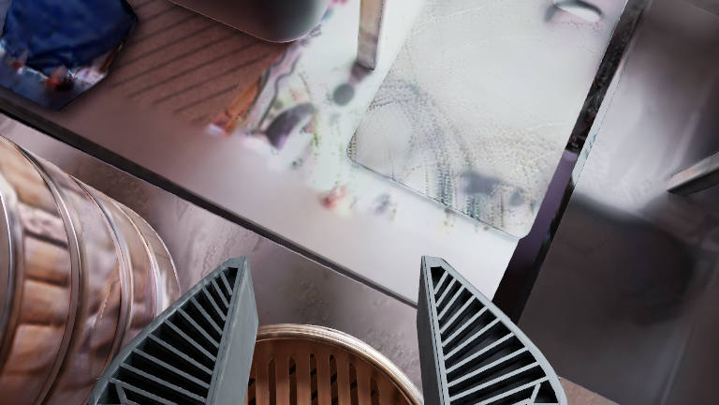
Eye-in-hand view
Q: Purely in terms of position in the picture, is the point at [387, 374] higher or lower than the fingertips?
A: lower
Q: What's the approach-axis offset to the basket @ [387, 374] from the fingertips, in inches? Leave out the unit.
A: 3.5
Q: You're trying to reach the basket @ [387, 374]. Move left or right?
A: right
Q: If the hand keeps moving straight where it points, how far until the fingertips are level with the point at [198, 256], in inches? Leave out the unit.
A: 9.3
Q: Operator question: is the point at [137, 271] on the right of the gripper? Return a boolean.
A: false
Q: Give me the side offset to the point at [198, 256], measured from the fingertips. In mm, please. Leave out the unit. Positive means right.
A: -142
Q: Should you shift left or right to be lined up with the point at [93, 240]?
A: left
